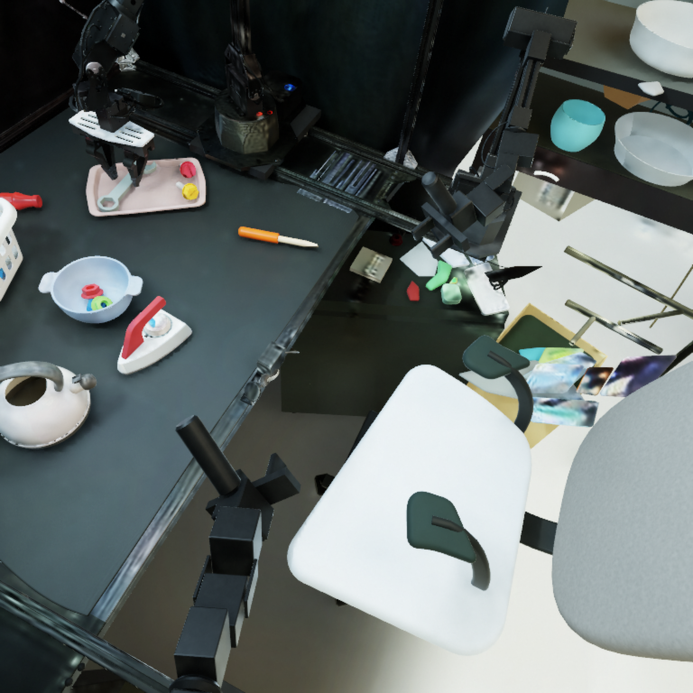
Give an estimate of the distance between point (x=31, y=49) and the white kettle at (x=41, y=412). (Unit: m)
0.817
Where along the depth axis is the blue pot at (x=64, y=283), counting from the camera? (Unit: m)
0.798
what is distance of point (x=344, y=182) to the camera
(Unit: m)
1.060
What's the distance from my viewpoint to the white kettle at (x=41, y=412)? (Unit: m)
0.649
I want to know how far the toy wrench at (x=124, y=186) is from the camera. (Unit: m)
0.957
What's the depth to point (x=129, y=300)? (Unit: m)
0.797
Depth of point (x=510, y=414) from the viewer? (Unit: m)
1.385
